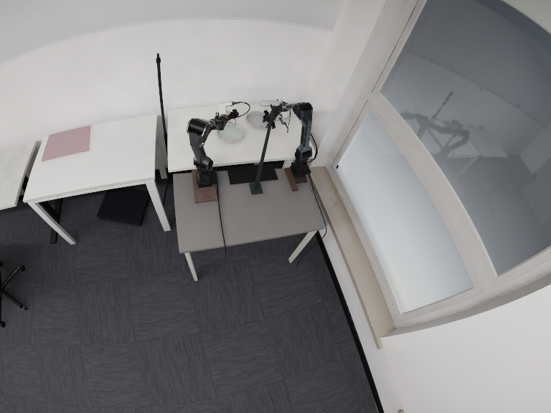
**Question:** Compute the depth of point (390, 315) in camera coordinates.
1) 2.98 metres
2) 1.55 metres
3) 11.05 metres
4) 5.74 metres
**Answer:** 2)

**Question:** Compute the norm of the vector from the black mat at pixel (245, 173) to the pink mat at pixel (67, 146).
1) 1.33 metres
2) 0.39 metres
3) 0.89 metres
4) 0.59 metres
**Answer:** 1)

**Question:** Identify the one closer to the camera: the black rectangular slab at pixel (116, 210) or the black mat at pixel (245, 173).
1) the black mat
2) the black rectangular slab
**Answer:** 1)

